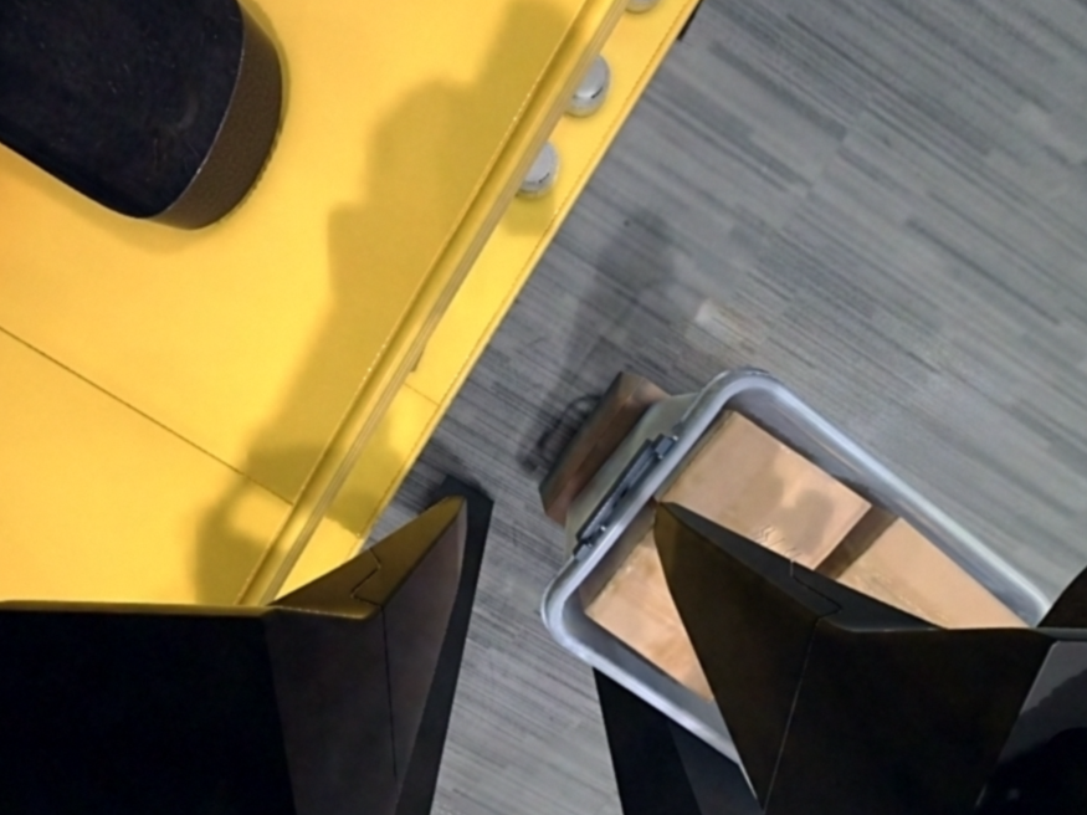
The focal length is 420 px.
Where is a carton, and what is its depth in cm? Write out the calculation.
Pixel: (613, 416)
Edges: (544, 509), (647, 380)
Apparent size = sqrt((647 - 544)^2 + (509 - 380)^2) = 165 px
True size ≈ 35.4 cm
Depth = focal length * true size / apparent size = 420 * 35.4 / 165 = 90.1 cm
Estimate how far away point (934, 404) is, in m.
1.049
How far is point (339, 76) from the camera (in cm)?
26.5
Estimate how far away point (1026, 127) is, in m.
0.955
